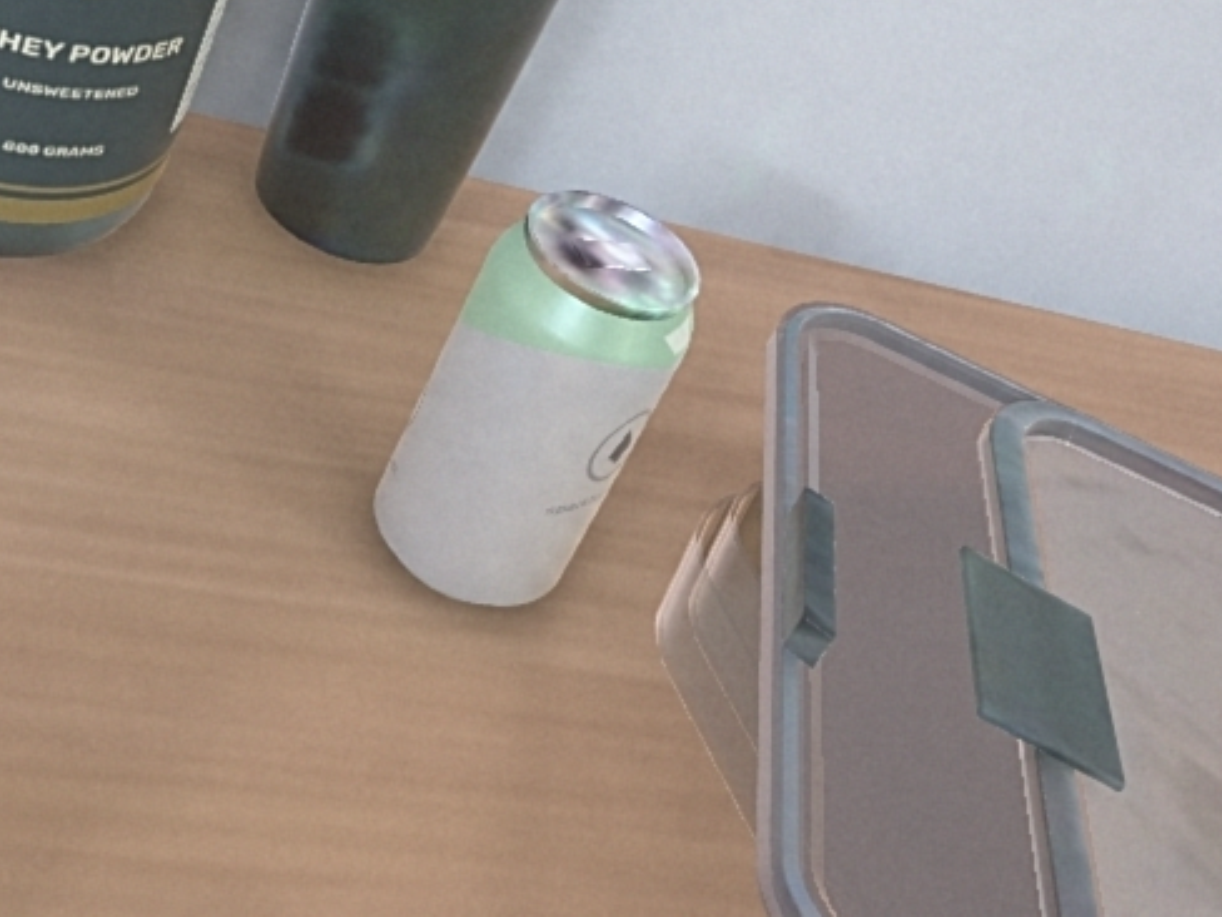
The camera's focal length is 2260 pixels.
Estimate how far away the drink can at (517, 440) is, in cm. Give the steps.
Physical span ≈ 12.8 cm
Opposite edges: (441, 593), (634, 208)
Span in pixels = √((634 - 441)² + (593 - 208)²) = 431 px
Distance = focal length × physical span / span in pixels = 2260 × 12.8 / 431 = 67.1 cm
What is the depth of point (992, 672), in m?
0.609
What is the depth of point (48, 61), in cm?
67.9
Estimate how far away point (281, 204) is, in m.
0.798
